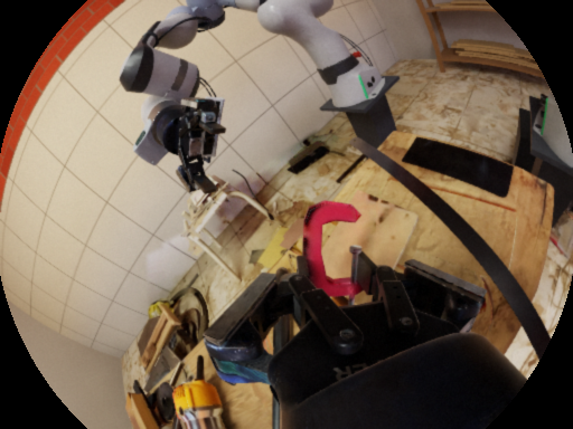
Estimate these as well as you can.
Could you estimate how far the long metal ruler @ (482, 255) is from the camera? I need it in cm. 15.5 cm
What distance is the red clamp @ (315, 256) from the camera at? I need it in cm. 15.4 cm
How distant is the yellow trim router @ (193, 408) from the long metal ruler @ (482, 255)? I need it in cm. 43.8 cm
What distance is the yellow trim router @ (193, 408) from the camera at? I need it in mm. 172 mm
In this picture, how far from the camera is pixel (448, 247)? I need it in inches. 7.6 in
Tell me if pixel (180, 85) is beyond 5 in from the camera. yes
